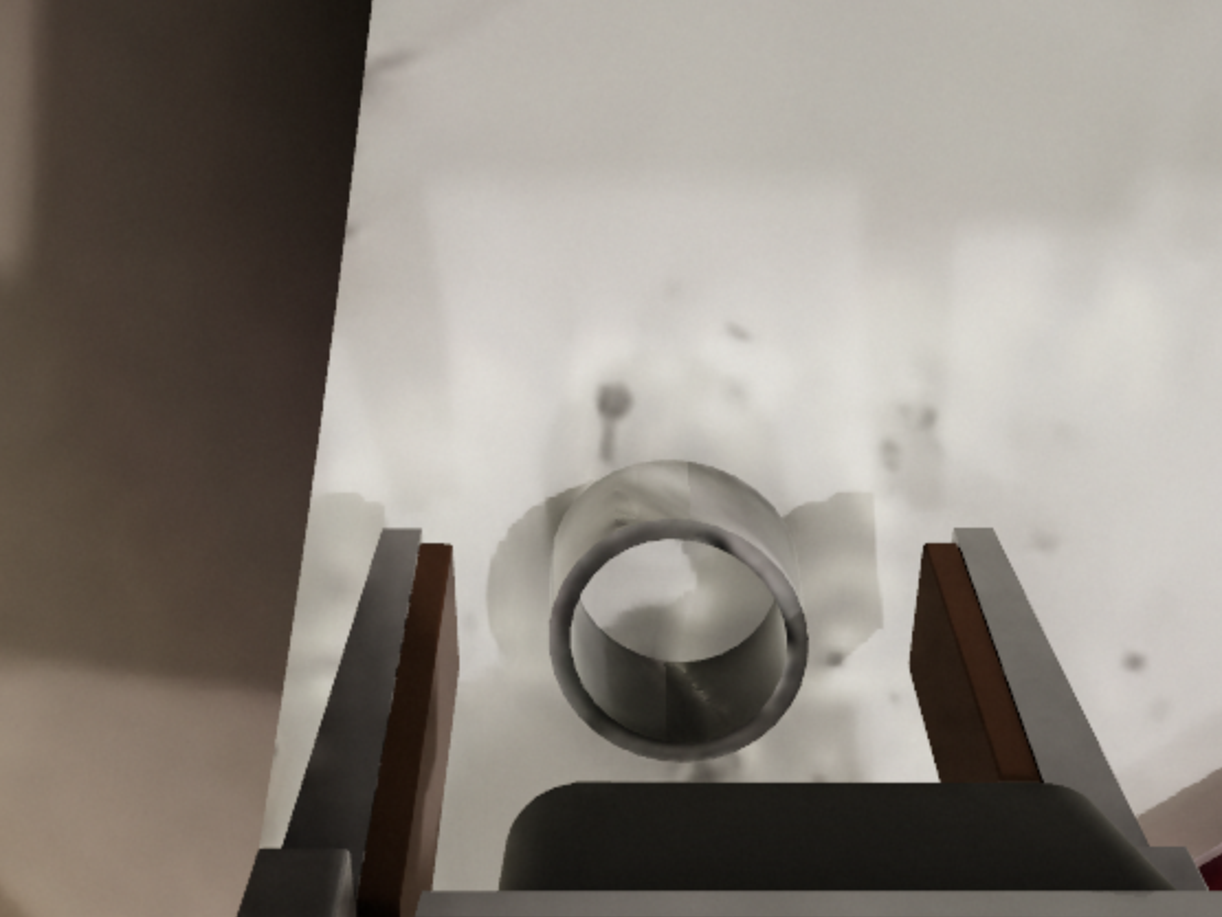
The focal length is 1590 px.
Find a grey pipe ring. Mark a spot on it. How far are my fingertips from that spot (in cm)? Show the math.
Where the fingertips would meet: pixel (685, 604), depth ≈ 15.3 cm
Grey pipe ring: pixel (730, 522), depth ≈ 15.5 cm
Forward = object depth − fingertip depth = 15.5 − 15.3 = 0.2 cm
Right of the fingertips ≈ 0.4 cm
Down from the fingertips ≈ -0.8 cm
Straight-line distance = √(forward² + right² + down²) = √(0.2² + 0.4² + (-0.8)²) = 0.9 cm
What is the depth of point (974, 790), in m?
0.061
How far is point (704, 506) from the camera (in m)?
0.156
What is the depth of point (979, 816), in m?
0.058
